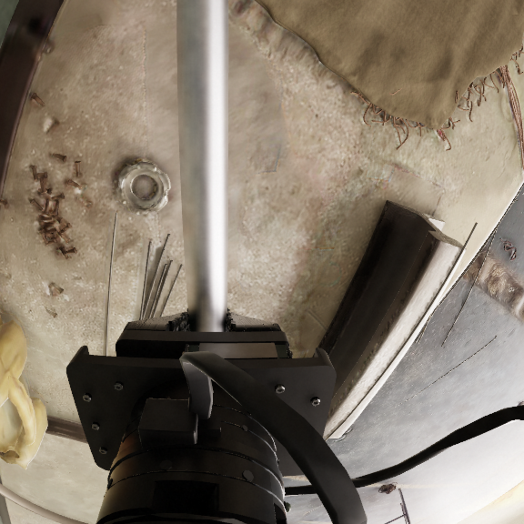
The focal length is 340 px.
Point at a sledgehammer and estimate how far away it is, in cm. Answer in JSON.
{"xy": [196, 32], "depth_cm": 11.9}
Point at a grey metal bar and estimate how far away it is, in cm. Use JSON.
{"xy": [421, 260], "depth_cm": 21.2}
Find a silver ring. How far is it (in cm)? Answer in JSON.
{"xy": [130, 174], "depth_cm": 22.6}
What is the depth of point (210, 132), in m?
0.141
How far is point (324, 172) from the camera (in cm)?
23.2
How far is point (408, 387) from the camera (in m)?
0.526
